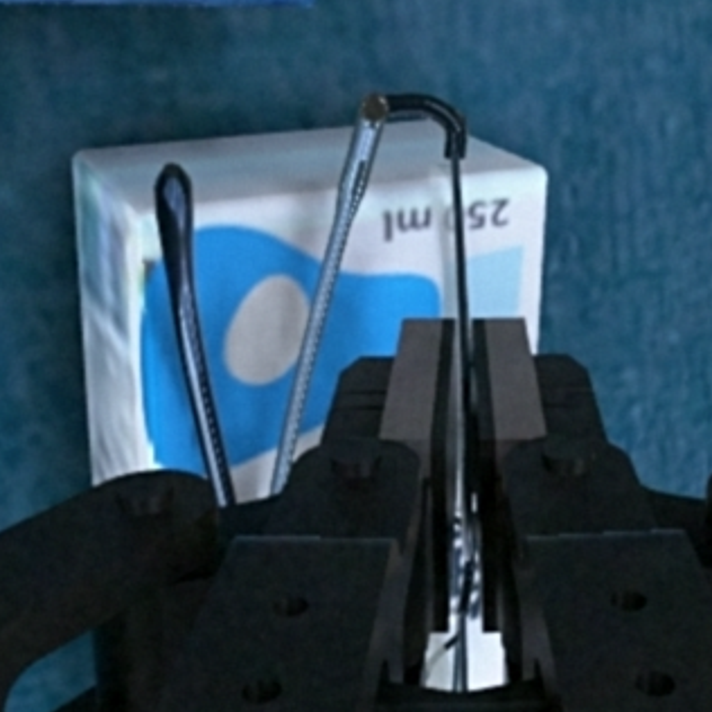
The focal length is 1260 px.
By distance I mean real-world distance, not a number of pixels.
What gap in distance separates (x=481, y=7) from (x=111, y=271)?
8.4 cm

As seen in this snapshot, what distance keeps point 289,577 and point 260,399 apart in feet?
0.31

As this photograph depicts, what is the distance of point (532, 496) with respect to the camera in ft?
0.36

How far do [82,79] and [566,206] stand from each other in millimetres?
97

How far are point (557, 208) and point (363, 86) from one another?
0.05 m

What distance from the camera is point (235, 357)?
18.0cm

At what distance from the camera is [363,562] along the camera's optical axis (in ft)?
0.31

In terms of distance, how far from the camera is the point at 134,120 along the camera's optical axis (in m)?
0.20

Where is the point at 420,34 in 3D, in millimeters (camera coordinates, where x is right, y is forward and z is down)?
(11, 218, -57)

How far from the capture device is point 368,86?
21.8cm

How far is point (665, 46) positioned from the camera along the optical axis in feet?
0.79

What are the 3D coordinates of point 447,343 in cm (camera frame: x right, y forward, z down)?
(1.1, 14.7, -0.2)

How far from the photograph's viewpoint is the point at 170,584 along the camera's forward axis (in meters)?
0.11

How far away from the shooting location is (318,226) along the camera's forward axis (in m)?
0.18
